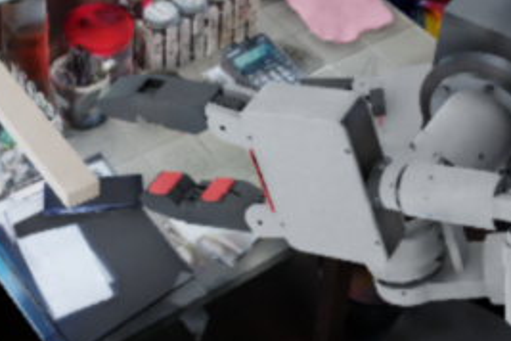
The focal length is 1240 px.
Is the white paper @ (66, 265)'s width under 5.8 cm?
no

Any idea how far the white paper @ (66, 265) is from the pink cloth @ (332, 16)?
74 cm

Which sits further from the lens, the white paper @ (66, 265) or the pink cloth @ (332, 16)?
the pink cloth

